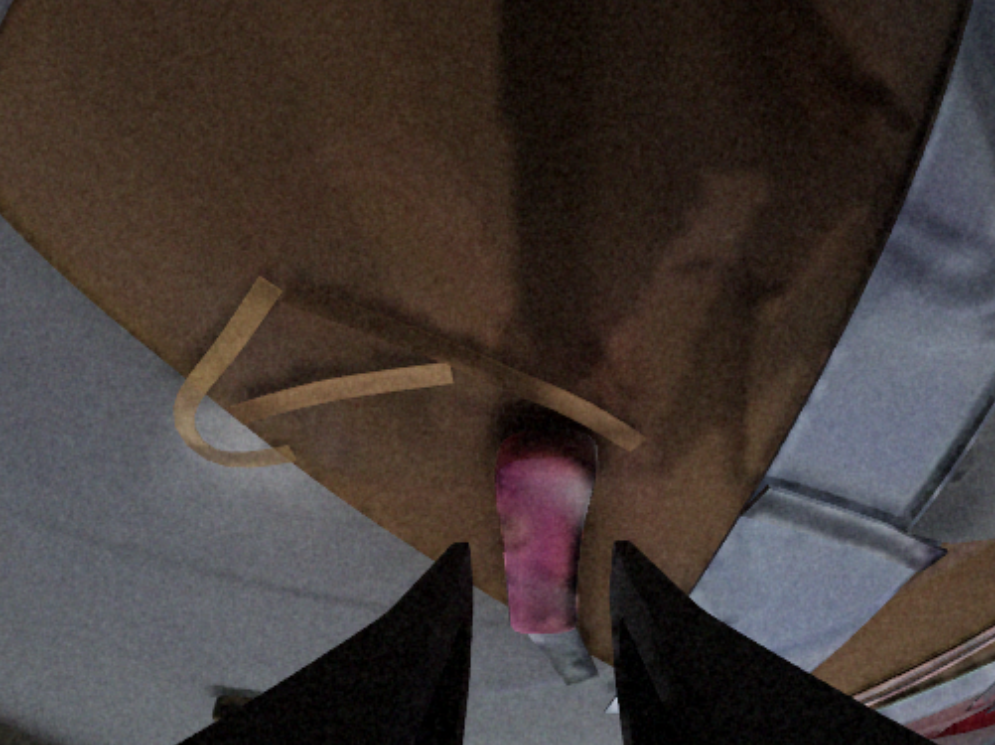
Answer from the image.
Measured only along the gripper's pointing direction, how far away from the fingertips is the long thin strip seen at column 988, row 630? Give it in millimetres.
43 mm

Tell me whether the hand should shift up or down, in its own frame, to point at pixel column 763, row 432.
Up

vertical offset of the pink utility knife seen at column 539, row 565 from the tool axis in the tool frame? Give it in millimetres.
Down 10 mm

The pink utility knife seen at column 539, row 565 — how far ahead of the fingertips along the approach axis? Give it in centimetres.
1.2 cm

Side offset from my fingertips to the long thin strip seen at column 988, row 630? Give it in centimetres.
Right 18.1 cm

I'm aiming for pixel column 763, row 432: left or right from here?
Right

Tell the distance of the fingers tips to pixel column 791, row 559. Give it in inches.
2.7 in

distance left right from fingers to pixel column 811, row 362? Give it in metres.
Right 0.048 m

